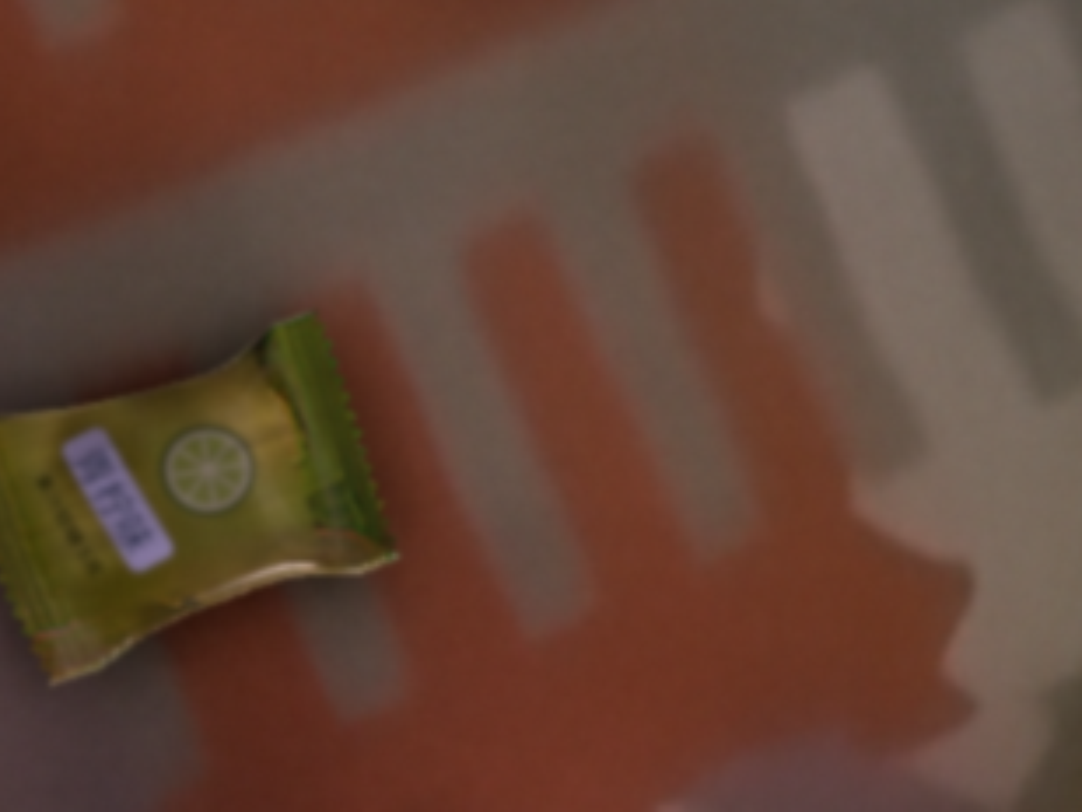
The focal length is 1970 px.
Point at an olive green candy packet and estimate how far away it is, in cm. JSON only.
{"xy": [271, 470], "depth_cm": 23.1}
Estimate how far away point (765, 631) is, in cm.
24.4
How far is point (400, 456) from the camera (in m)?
0.242
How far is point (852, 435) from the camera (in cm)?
24.6
